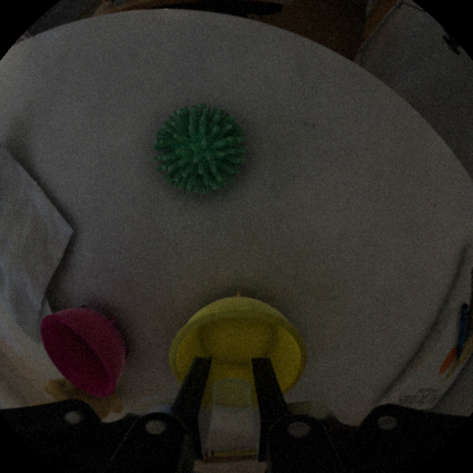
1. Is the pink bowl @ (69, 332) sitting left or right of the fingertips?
Left
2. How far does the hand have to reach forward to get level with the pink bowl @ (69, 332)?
Around 1.2 inches
